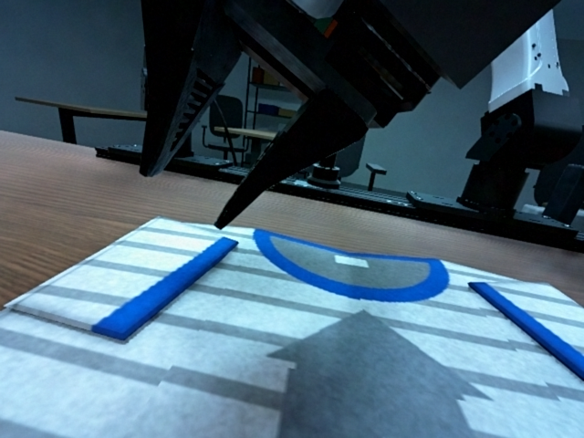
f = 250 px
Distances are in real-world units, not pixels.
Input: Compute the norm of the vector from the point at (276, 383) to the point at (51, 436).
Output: That's roughly 67 mm.
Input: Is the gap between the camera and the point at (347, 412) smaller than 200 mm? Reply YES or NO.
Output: YES
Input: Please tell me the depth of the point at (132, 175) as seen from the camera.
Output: 361 mm.
